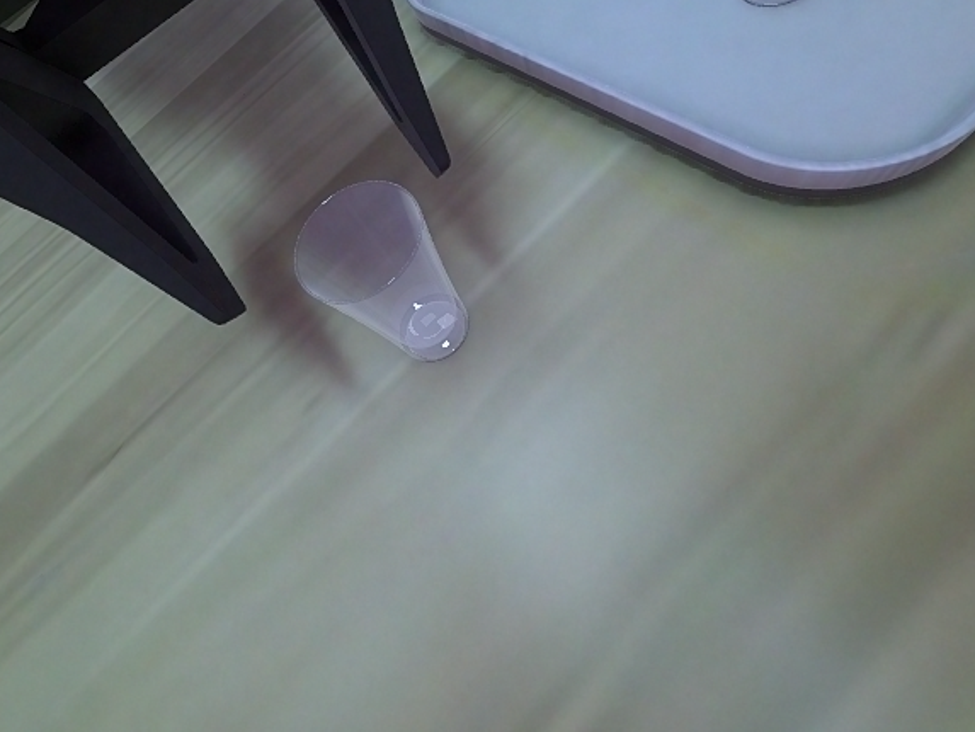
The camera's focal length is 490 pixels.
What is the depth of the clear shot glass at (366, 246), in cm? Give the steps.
Physical size ≈ 4.9 cm
Opposite edges: (312, 214), (462, 305)
Apparent size = √((462 − 312)² + (305 − 214)²) = 175 px
Distance = focal length × physical size ÷ apparent size = 490 × 4.9 ÷ 175 = 13.7 cm
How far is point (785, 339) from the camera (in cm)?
12.6
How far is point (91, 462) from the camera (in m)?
0.18
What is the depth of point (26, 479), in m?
0.19
